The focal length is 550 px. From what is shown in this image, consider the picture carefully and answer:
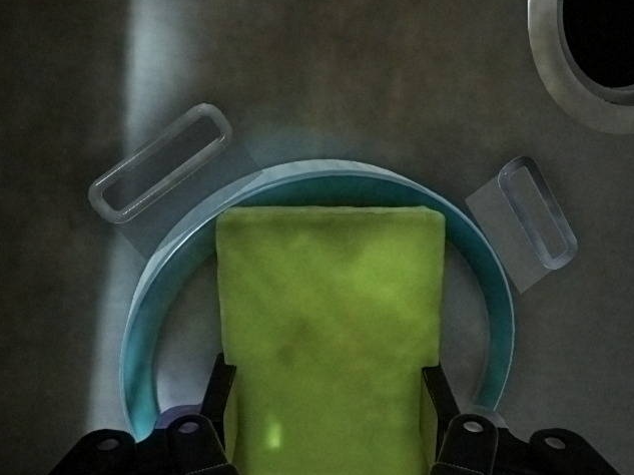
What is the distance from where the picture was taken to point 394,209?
0.172 metres

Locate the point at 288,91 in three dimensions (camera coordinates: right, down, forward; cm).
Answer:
(-1.0, -5.2, 19.9)

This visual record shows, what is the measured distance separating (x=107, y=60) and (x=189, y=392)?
0.118 m

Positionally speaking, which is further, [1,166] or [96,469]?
[1,166]

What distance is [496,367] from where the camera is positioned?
22.3 cm

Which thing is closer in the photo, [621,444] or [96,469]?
[96,469]

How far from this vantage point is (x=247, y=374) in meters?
0.172

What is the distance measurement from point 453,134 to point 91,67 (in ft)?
0.439

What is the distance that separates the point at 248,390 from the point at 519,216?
116mm

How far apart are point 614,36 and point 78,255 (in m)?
0.242

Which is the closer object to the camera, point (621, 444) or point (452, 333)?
point (452, 333)

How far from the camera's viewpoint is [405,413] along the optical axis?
0.575 ft

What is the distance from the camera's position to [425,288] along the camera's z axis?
0.166m

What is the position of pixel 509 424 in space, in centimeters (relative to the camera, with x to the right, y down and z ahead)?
(9.2, 9.0, 26.6)

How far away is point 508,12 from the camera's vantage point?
0.209 m

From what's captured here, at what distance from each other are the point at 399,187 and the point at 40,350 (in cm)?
14.4

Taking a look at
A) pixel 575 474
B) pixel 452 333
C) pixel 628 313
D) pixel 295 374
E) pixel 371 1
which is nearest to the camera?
pixel 575 474

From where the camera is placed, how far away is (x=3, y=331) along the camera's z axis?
200 mm

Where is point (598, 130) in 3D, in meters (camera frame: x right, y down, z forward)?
(0.118, -0.045, 0.233)

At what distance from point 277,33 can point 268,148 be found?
1.58 inches

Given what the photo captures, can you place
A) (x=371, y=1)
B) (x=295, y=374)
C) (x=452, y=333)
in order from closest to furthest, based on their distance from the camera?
(x=295, y=374), (x=371, y=1), (x=452, y=333)

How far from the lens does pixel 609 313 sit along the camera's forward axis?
261 millimetres

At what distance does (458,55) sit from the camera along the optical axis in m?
0.210
